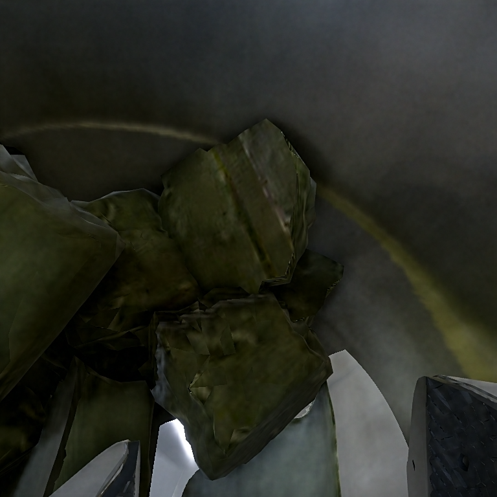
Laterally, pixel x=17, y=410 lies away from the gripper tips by 7.1 cm left.
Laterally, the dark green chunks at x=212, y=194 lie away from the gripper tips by 1.8 cm left.
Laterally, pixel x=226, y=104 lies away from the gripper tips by 1.2 cm left.
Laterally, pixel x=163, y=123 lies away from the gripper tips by 3.3 cm left.
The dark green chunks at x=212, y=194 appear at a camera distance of 9.2 cm.
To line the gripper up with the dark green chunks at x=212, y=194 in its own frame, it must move 7.1 cm up.
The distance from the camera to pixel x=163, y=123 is 9.1 cm.
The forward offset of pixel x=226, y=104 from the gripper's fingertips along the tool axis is 0.7 cm.
